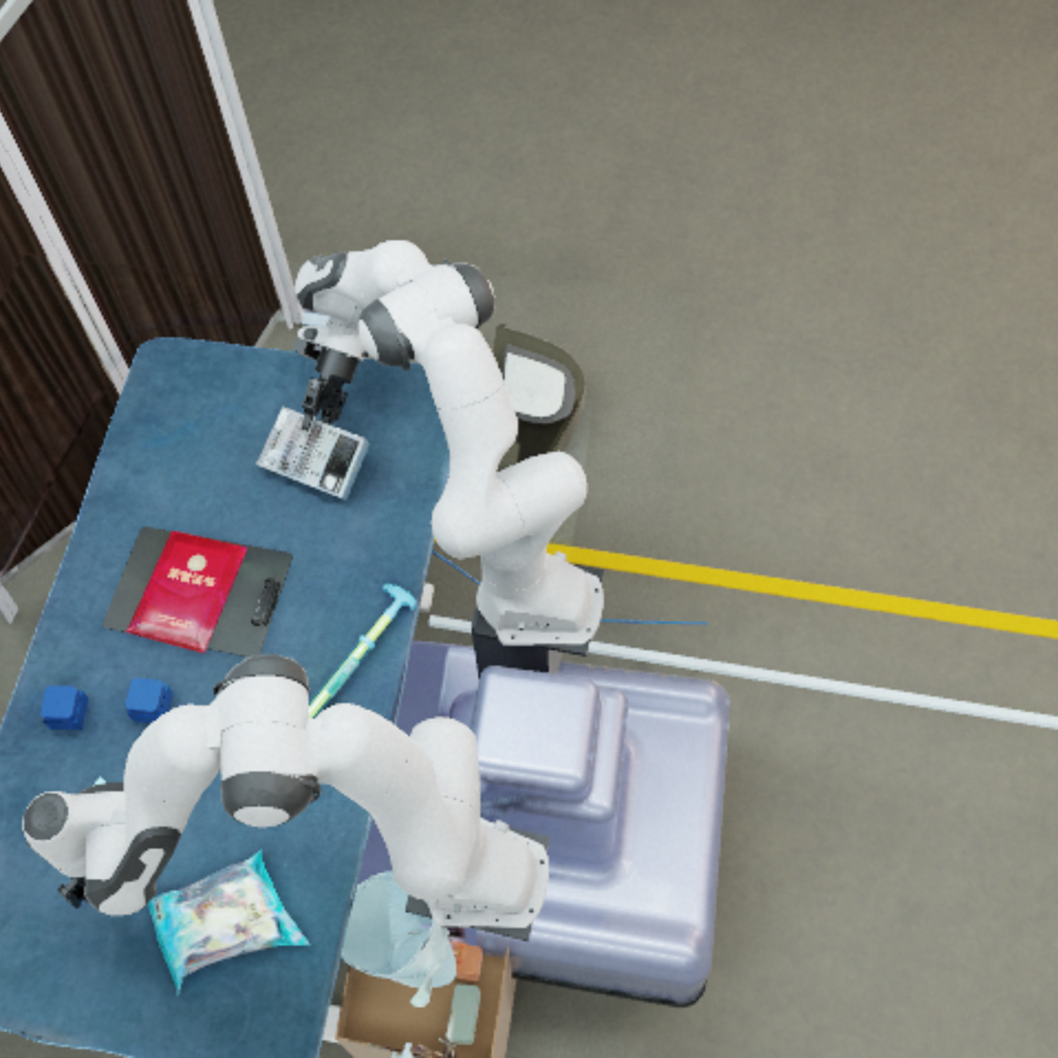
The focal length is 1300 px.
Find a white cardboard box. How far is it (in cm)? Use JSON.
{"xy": [285, 450], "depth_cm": 250.2}
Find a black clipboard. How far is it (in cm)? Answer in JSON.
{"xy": [261, 602], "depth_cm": 241.1}
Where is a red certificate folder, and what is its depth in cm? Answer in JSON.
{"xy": [195, 563], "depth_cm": 246.1}
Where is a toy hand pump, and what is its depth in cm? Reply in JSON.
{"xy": [349, 664], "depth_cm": 230.0}
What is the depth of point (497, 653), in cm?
241.4
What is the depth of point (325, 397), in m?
2.460
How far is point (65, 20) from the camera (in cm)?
236.3
